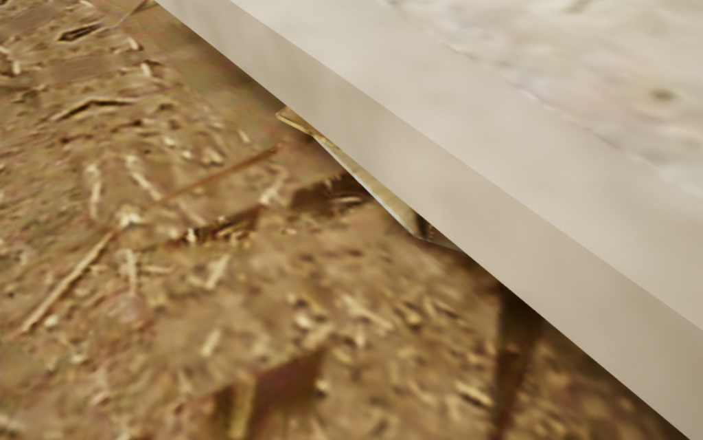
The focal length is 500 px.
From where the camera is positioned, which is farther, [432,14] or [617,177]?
[432,14]

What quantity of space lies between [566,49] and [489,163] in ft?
0.20

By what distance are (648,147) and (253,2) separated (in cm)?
13.3

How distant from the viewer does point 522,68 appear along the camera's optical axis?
14.5 cm

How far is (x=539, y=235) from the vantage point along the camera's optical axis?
0.11 meters

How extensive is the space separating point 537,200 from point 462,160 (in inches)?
0.78

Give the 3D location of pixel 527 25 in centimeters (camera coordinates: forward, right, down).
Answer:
(16.2, 5.8, -6.4)

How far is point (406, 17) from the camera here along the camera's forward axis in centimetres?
16.7

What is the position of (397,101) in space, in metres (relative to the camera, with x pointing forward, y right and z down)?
(0.134, 0.013, -0.032)

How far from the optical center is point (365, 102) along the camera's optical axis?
13.9cm

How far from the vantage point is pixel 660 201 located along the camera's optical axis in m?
0.11

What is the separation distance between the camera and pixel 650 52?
14.9cm

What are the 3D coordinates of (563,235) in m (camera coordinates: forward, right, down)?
(0.103, 0.044, 0.003)

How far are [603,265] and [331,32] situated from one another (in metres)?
0.11

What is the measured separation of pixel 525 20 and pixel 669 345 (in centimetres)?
11.4

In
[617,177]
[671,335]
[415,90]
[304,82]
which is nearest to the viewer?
[671,335]

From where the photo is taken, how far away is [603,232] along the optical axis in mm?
102

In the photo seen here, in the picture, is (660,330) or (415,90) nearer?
(660,330)

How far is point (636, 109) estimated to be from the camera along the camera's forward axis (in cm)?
13.0

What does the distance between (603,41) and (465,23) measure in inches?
1.69

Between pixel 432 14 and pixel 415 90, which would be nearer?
pixel 415 90

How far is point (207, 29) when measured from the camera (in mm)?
205

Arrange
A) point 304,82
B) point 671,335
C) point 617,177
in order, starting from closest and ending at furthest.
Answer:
point 671,335
point 617,177
point 304,82
